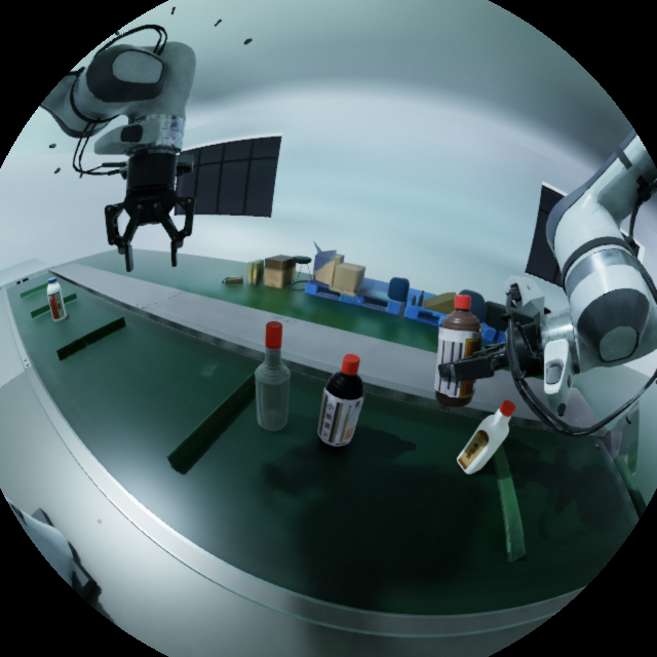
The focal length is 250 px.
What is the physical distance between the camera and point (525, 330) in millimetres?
267

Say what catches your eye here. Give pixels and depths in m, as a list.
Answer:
- white bottle (486, 433): 0.391 m
- brown bottle (454, 335): 0.350 m
- black bottle (334, 416): 0.430 m
- green belt cleat (507, 509): 0.318 m
- clear bottle (276, 388): 0.443 m

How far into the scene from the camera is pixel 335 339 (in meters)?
0.90

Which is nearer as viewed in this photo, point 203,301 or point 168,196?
point 168,196

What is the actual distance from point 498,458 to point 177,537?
0.65 metres

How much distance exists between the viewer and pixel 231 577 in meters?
0.20

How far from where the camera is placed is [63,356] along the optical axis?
1.636 feet

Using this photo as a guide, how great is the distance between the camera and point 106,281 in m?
1.16

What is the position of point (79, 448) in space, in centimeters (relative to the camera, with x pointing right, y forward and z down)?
(-48.9, 27.8, 23.5)

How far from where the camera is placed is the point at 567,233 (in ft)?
0.54

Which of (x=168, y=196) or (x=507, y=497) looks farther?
(x=507, y=497)

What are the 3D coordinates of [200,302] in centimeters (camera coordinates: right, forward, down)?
(-58.6, 104.8, -12.0)

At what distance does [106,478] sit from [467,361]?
24.15 inches

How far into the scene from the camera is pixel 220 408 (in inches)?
18.95

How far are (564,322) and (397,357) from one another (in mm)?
632

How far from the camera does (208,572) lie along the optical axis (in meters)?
0.19

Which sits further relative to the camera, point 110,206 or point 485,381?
point 485,381

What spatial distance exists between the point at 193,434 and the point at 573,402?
4.128 ft
